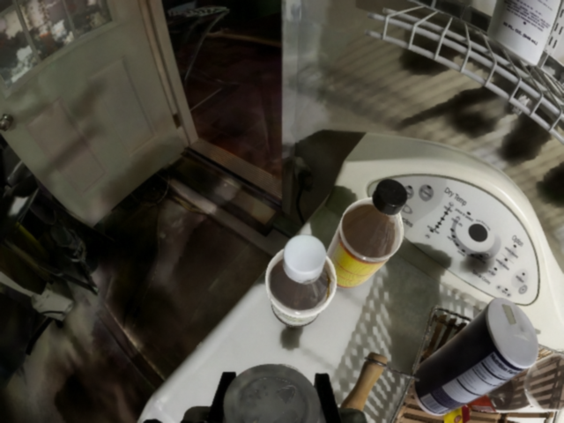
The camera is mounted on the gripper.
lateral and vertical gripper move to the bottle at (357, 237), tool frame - right 2.9 inches / up 2.3 inches
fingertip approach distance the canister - 1.4 inches
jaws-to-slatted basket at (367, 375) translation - right 2.9 inches / down 1.9 inches / forward 1.8 inches
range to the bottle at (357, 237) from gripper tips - 5.9 inches
